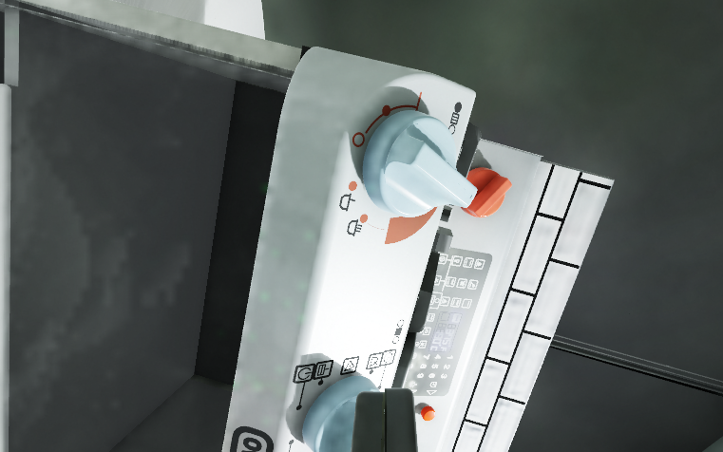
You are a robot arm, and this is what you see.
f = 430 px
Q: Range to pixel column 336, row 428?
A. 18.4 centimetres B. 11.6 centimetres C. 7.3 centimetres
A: A
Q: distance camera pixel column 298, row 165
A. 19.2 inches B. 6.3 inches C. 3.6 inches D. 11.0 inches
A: B
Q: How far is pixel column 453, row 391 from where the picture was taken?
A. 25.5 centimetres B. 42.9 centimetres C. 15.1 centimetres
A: B
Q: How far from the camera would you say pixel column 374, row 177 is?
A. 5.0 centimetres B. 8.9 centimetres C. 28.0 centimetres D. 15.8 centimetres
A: D
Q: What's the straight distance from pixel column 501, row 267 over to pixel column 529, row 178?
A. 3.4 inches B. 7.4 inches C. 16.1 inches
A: A
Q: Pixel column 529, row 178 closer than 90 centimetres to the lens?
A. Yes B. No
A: A
